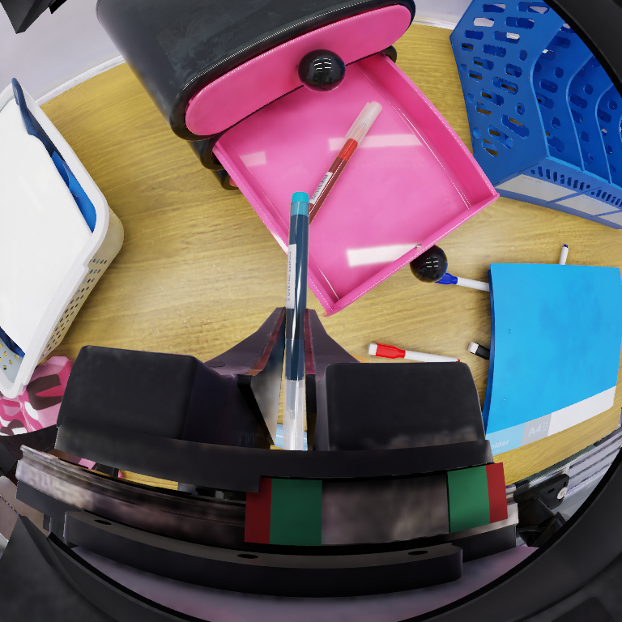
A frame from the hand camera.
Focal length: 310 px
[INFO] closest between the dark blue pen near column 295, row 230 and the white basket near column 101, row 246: The dark blue pen
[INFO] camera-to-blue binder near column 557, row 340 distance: 302 mm
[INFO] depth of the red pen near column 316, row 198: 226 mm
